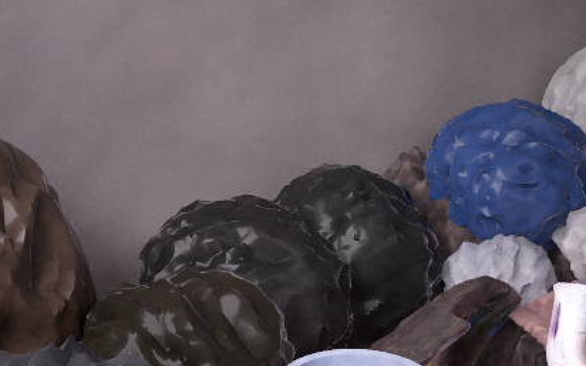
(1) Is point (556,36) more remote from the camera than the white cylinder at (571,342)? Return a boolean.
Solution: True
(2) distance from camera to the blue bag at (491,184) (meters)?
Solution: 4.14m.
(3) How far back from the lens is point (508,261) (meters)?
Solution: 4.12m.
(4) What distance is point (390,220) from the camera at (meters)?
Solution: 4.08m.
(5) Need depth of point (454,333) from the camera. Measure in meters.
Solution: 3.79m.
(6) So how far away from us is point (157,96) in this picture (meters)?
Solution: 4.08m.
